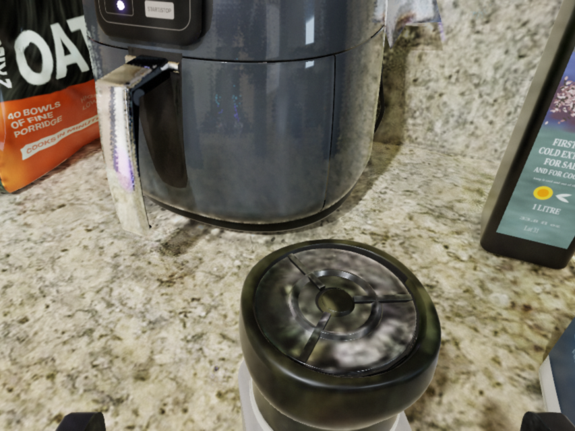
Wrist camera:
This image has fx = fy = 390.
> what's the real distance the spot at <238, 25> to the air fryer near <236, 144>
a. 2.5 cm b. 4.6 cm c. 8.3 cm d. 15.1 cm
c. 8.3 cm
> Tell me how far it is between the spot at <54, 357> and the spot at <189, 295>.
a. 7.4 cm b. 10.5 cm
b. 10.5 cm
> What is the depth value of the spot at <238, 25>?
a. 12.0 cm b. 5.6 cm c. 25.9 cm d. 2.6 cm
c. 25.9 cm
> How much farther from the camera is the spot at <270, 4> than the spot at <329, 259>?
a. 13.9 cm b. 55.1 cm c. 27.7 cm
a. 13.9 cm
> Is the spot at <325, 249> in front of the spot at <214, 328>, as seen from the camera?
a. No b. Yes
b. Yes
